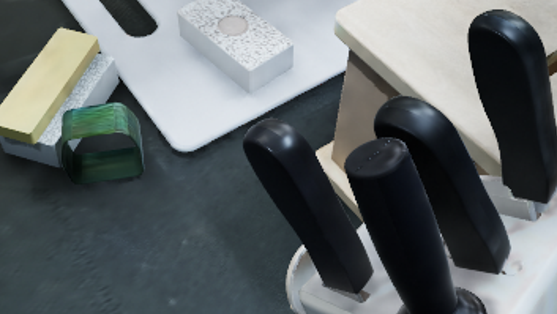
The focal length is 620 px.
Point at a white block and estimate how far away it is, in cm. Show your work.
Pixel: (231, 46)
Edges: (192, 1), (279, 75)
Span in the image = √((279 − 192)² + (75 − 1)²) = 114 px
True span ≈ 7.4 cm
Distance = focal length × true span ÷ span in the image = 620 × 7.4 ÷ 114 = 40.2 cm
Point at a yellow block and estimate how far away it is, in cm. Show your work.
Pixel: (52, 67)
Edges: (26, 71), (66, 98)
Span in the image = √((66 − 26)² + (98 − 71)²) = 48 px
True span ≈ 2.7 cm
Distance = focal length × true span ÷ span in the image = 620 × 2.7 ÷ 48 = 34.9 cm
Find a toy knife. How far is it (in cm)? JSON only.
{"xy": [497, 48], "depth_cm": 15.7}
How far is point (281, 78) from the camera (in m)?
0.385
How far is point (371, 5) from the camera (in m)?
0.273
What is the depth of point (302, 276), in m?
0.213
